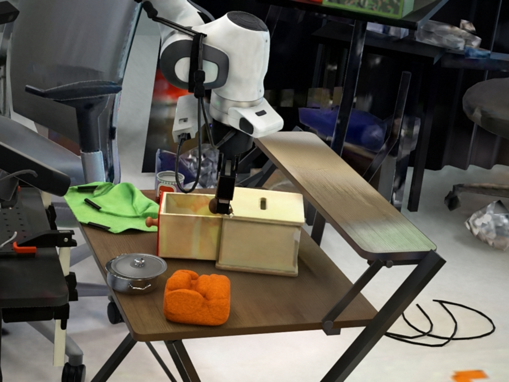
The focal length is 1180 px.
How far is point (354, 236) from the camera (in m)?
2.069
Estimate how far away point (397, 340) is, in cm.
349.4
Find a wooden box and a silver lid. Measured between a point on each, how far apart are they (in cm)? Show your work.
Wooden box: at (251, 234), depth ≈ 216.6 cm
Silver lid: at (129, 261), depth ≈ 209.5 cm
Difference in the image plane ≈ 22.2 cm
Depth difference = 216.6 − 209.5 = 7.1 cm
Distance = √(difference in the image plane² + depth difference²) = √(22.2² + 7.1²) = 23.3 cm
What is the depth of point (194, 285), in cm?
199.9
